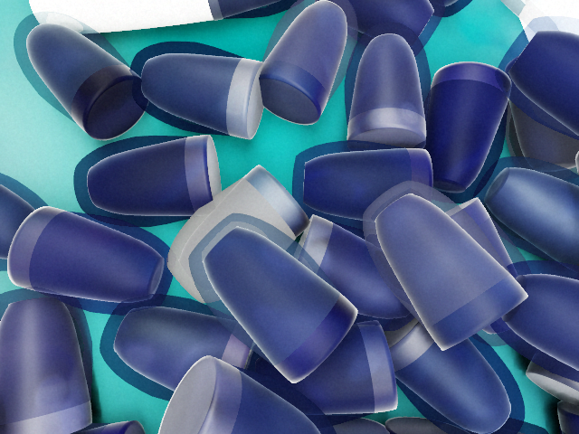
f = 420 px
- How far does the point at (386, 408) lie from the point of view of this shot, in centimetres?
- approx. 16.7 cm
- How much distance separates the camera from the point at (413, 169), in centimetres?
- approx. 18.0 cm
- How far does the camera sit from the point at (575, 404), in centimetres?
- approx. 18.7 cm
- What is the depth value of the point at (7, 126), in centimetres?
- approx. 21.5 cm
- what is distance of the point at (182, 294) to the camera
Give it in centimetres.
- approx. 20.2 cm
- Tell me the distance between the point at (386, 408) and the point at (7, 126). Give it in centimetres.
- approx. 22.5 cm
